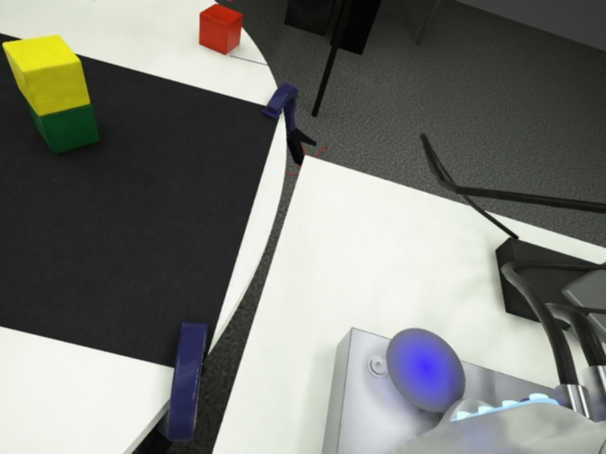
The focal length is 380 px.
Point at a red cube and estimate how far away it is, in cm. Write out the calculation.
Location: (224, 29)
Endpoints: (217, 51), (222, 5)
Size in pixels = sqrt((222 - 217)^2 + (51 - 5)^2) = 46 px
True size: about 7.0 cm
Distance = focal length * true size / size in pixels = 380 * 7.0 / 46 = 57.8 cm
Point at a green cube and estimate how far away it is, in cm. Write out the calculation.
Location: (79, 126)
Endpoints: (37, 128), (93, 111)
Size in pixels = sqrt((93 - 37)^2 + (128 - 111)^2) = 59 px
True size: about 6.5 cm
Distance = focal length * true size / size in pixels = 380 * 6.5 / 59 = 41.9 cm
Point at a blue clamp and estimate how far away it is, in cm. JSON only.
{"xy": [295, 135], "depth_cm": 60.1}
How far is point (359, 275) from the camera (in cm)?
38.8
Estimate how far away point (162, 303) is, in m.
0.328
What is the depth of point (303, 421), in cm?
29.3
